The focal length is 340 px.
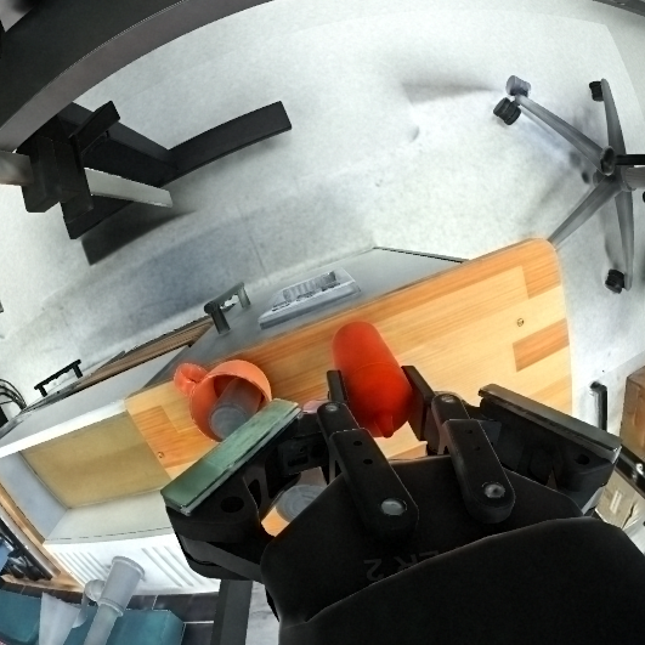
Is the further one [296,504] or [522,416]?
[296,504]

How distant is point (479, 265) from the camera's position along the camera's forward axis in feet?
0.806

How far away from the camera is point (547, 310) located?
10.13 inches

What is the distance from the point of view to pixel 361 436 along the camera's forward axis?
0.096m

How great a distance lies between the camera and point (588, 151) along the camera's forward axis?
622 millimetres

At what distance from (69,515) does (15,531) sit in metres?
0.102

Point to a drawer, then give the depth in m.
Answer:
(78, 372), 0.665 m

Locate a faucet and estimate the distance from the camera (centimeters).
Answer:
(125, 584), 28.0 centimeters

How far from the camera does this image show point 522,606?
0.024 m

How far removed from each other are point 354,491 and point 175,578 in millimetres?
427

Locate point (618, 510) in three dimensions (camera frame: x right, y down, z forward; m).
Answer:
(1.322, 0.813, 0.958)

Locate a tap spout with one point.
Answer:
[60, 626]

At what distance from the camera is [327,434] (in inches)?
4.18

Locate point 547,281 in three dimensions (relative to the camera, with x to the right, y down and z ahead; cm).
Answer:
(19.2, -3.7, 25.1)

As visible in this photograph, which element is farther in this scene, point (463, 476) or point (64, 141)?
point (64, 141)

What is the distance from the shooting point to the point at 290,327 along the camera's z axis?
317 millimetres

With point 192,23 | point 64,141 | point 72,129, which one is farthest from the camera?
point 72,129

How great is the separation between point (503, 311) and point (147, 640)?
495 millimetres

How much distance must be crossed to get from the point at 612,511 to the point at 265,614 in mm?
1664

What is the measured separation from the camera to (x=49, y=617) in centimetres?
14.6
